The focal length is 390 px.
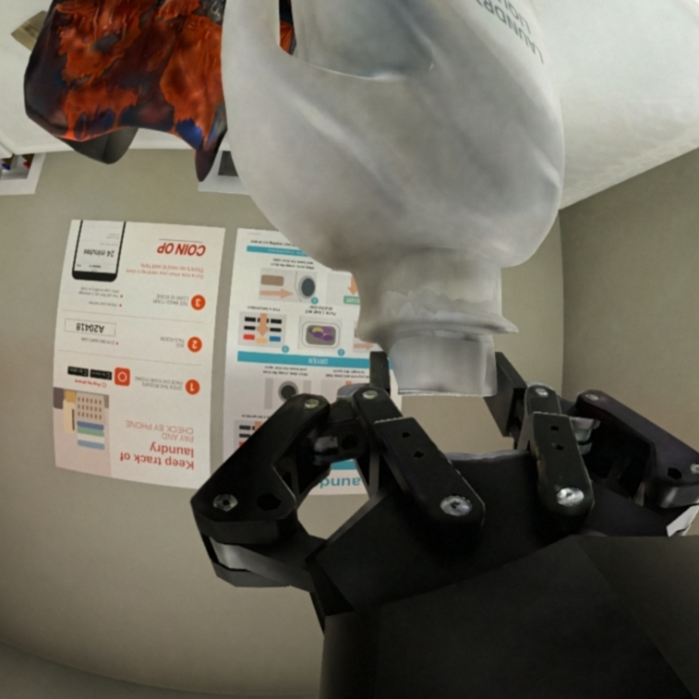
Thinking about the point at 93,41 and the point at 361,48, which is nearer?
the point at 361,48

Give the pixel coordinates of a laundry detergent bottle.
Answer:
[430,135]

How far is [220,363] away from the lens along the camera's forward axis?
824 mm

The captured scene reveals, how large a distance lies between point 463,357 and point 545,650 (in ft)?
0.369

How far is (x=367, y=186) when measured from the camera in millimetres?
109

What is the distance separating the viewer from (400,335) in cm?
14.9

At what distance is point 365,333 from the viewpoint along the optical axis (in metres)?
0.155

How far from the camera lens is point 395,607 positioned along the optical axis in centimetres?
4.3

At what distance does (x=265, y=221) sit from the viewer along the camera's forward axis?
841mm

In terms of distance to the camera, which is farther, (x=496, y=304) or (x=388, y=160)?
(x=496, y=304)

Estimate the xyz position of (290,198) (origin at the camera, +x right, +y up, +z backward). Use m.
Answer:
(-0.022, 0.054, -0.131)

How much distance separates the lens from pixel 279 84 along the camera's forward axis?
0.095 m

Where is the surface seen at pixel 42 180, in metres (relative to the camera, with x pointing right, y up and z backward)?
(-0.802, 0.410, -0.711)

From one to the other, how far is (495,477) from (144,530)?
3.171ft

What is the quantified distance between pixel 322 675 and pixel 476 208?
137 millimetres

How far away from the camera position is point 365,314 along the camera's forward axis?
0.507ft

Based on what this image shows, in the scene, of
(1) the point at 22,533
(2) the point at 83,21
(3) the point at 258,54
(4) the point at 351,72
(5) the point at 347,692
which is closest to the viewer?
(5) the point at 347,692
